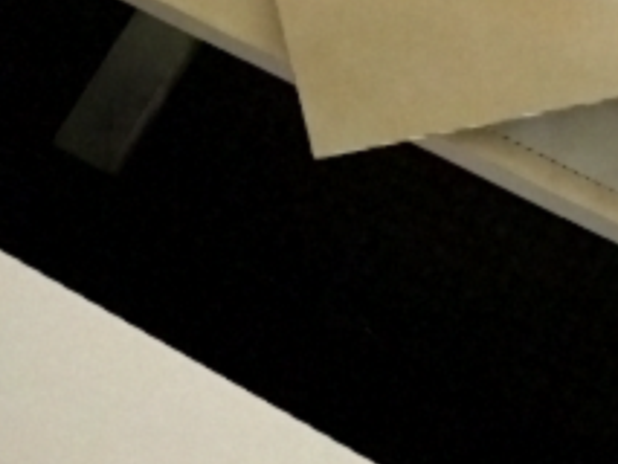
Compare the depth of point (88, 146) and point (602, 213); which is closer to the camera? Answer in a sentence. The closer one is point (602, 213).
Compare the depth of point (471, 42) and point (474, 279); which is closer to the camera? Answer in a sentence. The closer one is point (471, 42).
Compare the depth of point (105, 62) and point (587, 332); which is closer to the camera? Answer in a sentence. The closer one is point (587, 332).
Is point (349, 172) nearer than 970 mm to the camera or not? no
